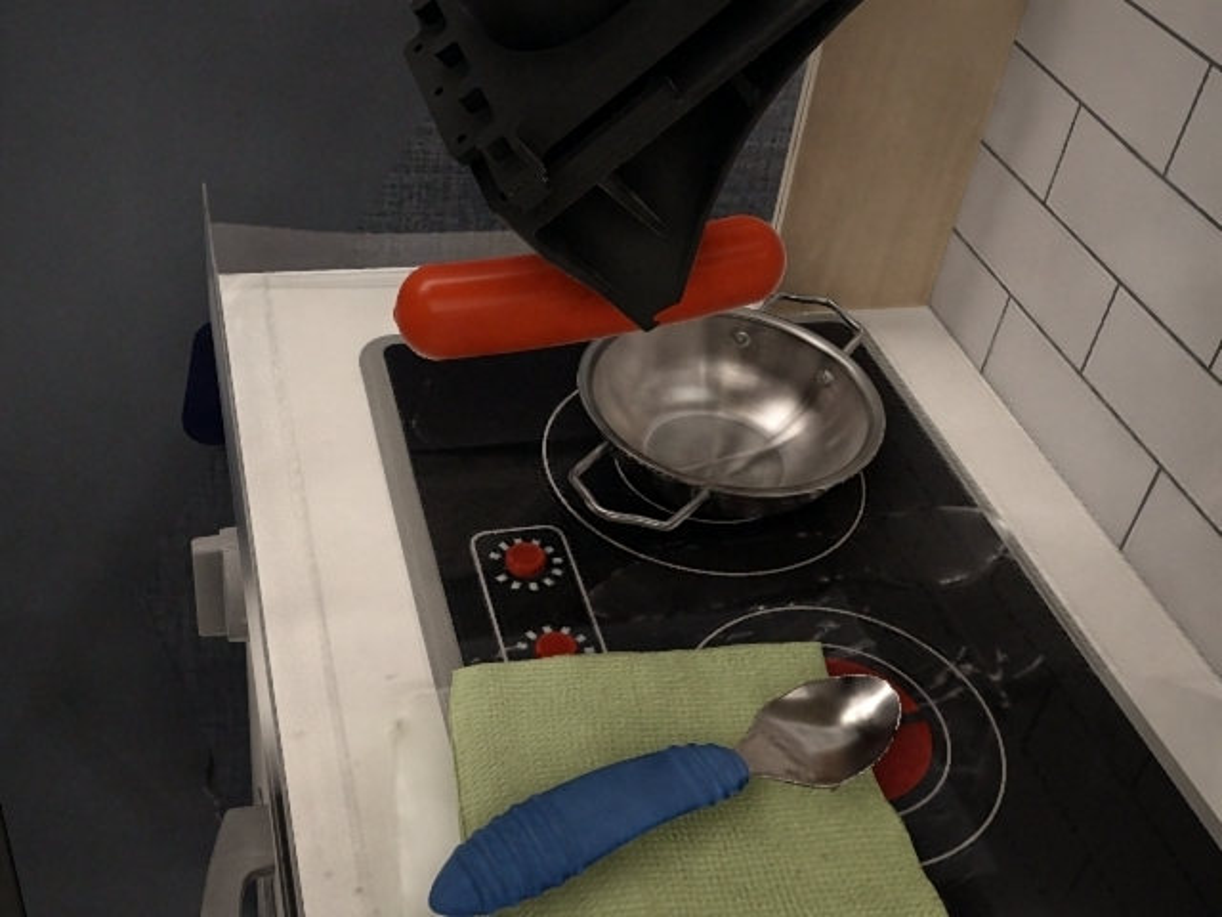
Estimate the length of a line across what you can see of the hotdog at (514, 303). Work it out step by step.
True span ≈ 2.6 cm
Endpoints: (510, 256), (520, 351)
Span in pixels = √((520 − 510)² + (351 − 256)²) = 96 px
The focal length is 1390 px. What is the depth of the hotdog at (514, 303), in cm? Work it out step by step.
Depth = focal length × true span / span in pixels = 1390 × 2.6 / 96 = 37.6 cm
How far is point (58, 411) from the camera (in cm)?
62.9
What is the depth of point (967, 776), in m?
0.372
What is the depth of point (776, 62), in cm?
32.3
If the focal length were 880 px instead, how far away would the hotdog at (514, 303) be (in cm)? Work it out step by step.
Depth = focal length × true span / span in pixels = 880 × 2.6 / 96 = 23.8 cm
